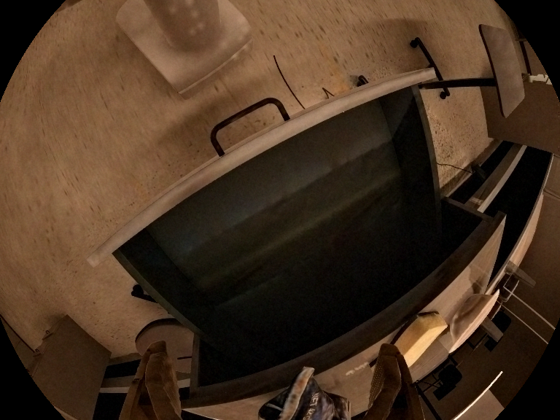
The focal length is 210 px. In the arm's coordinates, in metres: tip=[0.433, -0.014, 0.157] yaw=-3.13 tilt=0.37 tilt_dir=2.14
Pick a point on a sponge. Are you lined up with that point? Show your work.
Sponge: at (418, 343)
Where the gripper would land: (246, 215)
Offset right in the image ≈ 0.174 m
Offset up in the image ≈ -0.081 m
Image right, in the arm's axes = (cos(yaw), sin(yaw)) = (cos(-3.13), sin(-3.13)) = (-1.000, -0.012)
Image up, in the arm's axes = (-sin(yaw), cos(yaw)) = (0.012, -1.000)
Move = offset right × image right + offset up × image up = 0.174 × (-1.000, -0.012) + (-0.081) × (0.012, -1.000) = (-0.175, 0.079) m
Target = tip + move = (0.433, -0.014) + (-0.175, 0.079) = (0.258, 0.065) m
Length of the move = √((-0.175)² + 0.079²) = 0.192 m
Lined up (within 0.02 m)? 0.192 ≥ 0.02, so no
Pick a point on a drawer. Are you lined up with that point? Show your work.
Drawer: at (304, 219)
Where the gripper would land: (246, 215)
Offset right in the image ≈ 0.103 m
Offset up in the image ≈ -0.016 m
Image right, in the arm's axes = (cos(yaw), sin(yaw)) = (cos(-3.13), sin(-3.13)) = (-1.000, -0.012)
Image up, in the arm's axes = (-sin(yaw), cos(yaw)) = (0.012, -1.000)
Move = offset right × image right + offset up × image up = 0.103 × (-1.000, -0.012) + (-0.016) × (0.012, -1.000) = (-0.103, 0.015) m
Target = tip + move = (0.433, -0.014) + (-0.103, 0.015) = (0.330, 0.001) m
Length of the move = √((-0.103)² + 0.015²) = 0.104 m
Lined up (within 0.02 m)? 0.104 ≥ 0.02, so no
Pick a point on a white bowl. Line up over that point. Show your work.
White bowl: at (464, 322)
Where the gripper would land: (246, 215)
Offset right in the image ≈ 0.322 m
Offset up in the image ≈ -0.124 m
Image right, in the arm's axes = (cos(yaw), sin(yaw)) = (cos(-3.13), sin(-3.13)) = (-1.000, -0.012)
Image up, in the arm's axes = (-sin(yaw), cos(yaw)) = (0.012, -1.000)
Move = offset right × image right + offset up × image up = 0.322 × (-1.000, -0.012) + (-0.124) × (0.012, -1.000) = (-0.323, 0.120) m
Target = tip + move = (0.433, -0.014) + (-0.323, 0.120) = (0.110, 0.106) m
Length of the move = √((-0.323)² + 0.120²) = 0.345 m
Lined up before moving (within 0.02 m)? 0.345 ≥ 0.02, so no
